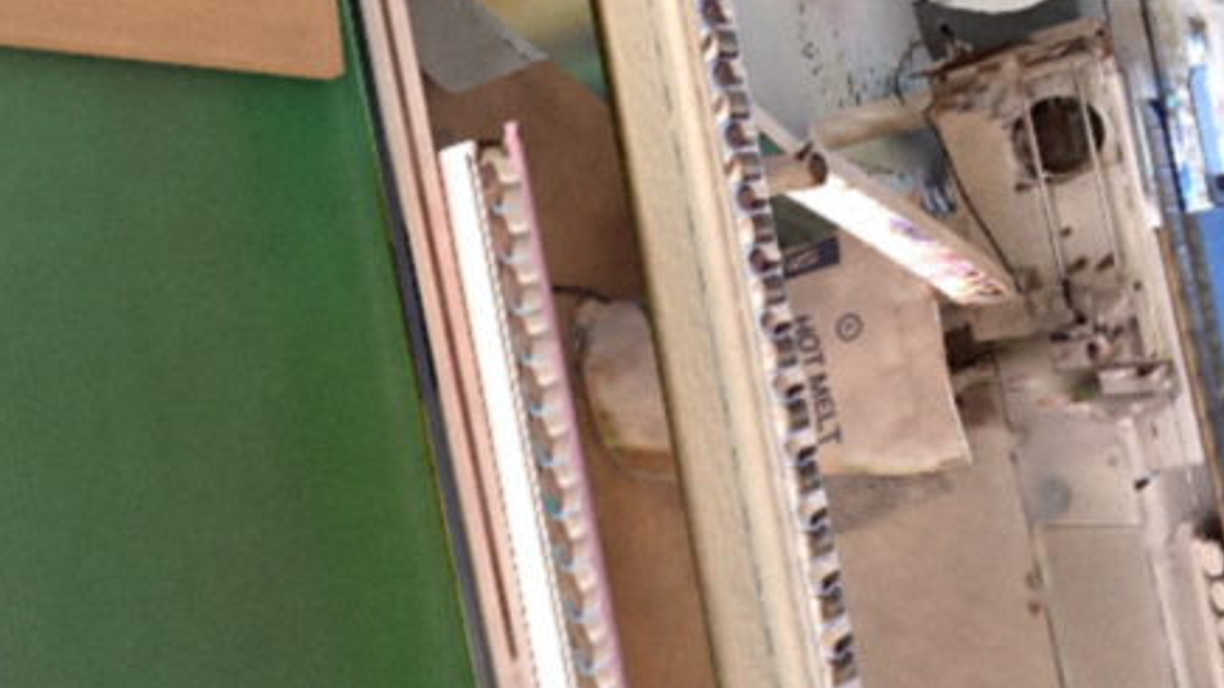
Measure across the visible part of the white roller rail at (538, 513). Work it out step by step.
True span ≈ 6.1 cm
Endpoints: (508, 519), (592, 503)
Span in the image = √((592 − 508)² + (519 − 503)²) = 86 px
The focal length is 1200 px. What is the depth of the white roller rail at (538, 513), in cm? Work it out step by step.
Distance from the camera = focal length × true span / span in the image = 1200 × 6.1 / 86 = 85.1 cm
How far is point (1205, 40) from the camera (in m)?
2.295
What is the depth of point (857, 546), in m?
2.174
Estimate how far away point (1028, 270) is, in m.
1.938
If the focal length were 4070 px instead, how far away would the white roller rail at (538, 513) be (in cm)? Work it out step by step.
Distance from the camera = focal length × true span / span in the image = 4070 × 6.1 / 86 = 288.7 cm
